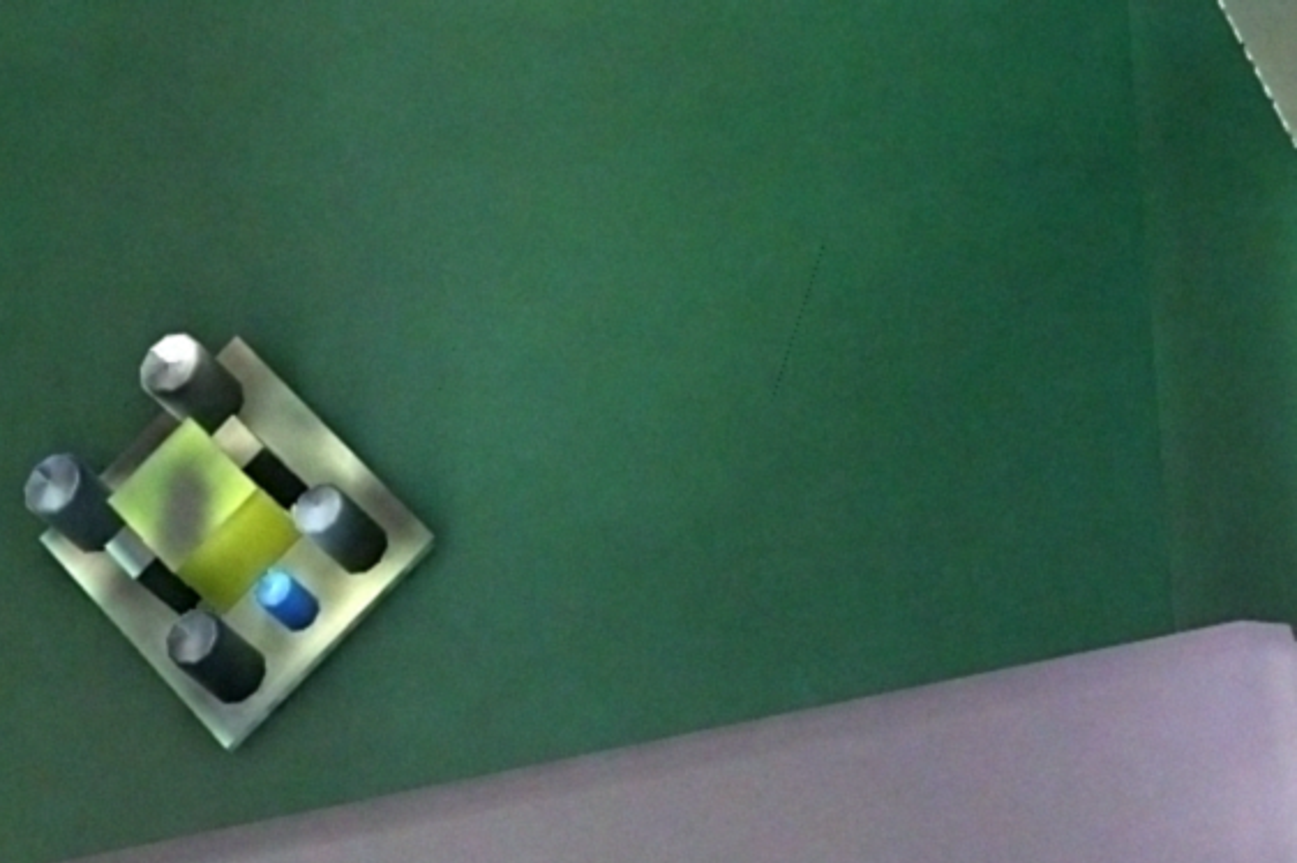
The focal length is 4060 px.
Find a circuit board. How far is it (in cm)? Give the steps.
Location: (266, 580)
Endpoints: (115, 625), (321, 422)
Apparent size = sqrt((321 - 115)**2 + (625 - 422)**2) = 289 px
Real size ~ 4.2 cm
Depth = focal length * real size / apparent size = 4060 * 4.2 / 289 = 59.0 cm
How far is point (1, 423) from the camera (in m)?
0.62
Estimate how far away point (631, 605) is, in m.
0.56
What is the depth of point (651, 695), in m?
0.55
